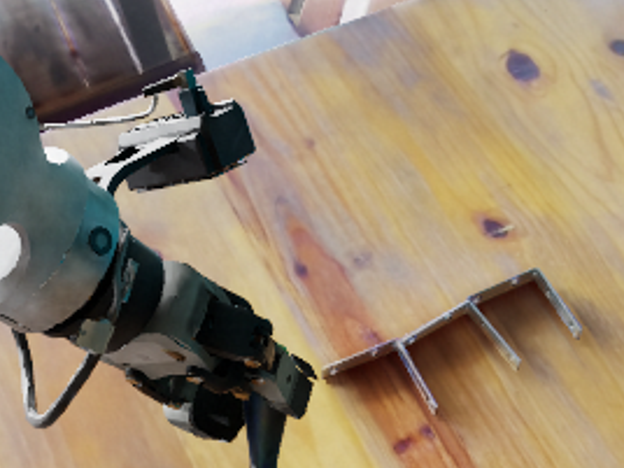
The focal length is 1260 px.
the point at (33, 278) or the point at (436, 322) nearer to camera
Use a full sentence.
Of the point at (33, 278) and the point at (436, 322), the shallower in depth is the point at (33, 278).
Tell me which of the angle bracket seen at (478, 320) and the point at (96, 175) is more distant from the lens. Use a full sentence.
Between the angle bracket seen at (478, 320) and the point at (96, 175), the more distant from the lens is the angle bracket seen at (478, 320).
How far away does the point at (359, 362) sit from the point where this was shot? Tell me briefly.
The depth at the point at (359, 362) is 89.9cm.
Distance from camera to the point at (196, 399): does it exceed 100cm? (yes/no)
No.
